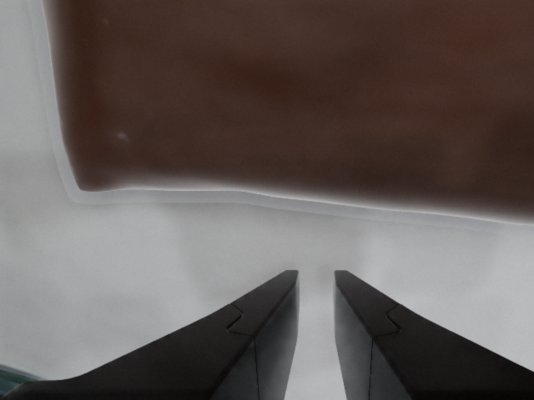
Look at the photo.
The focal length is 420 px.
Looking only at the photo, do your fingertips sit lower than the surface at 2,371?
No.
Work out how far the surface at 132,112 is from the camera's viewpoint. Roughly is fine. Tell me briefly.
Depth: 11 centimeters.
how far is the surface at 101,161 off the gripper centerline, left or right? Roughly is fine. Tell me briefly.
It comes to 7 centimeters to the left.
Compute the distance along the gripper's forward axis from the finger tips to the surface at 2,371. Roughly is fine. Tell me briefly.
Roughly 7 centimeters.
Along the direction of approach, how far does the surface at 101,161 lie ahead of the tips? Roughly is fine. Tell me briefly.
Looks like 2 centimeters.
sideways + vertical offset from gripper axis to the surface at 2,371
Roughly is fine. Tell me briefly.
Move 17 centimeters to the left and 10 centimeters down to align with the surface at 2,371.
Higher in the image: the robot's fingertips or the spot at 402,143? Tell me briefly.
In the image, the spot at 402,143 appears higher than the robot's fingertips.
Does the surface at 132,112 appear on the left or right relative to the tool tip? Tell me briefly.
Left, judging by the image.
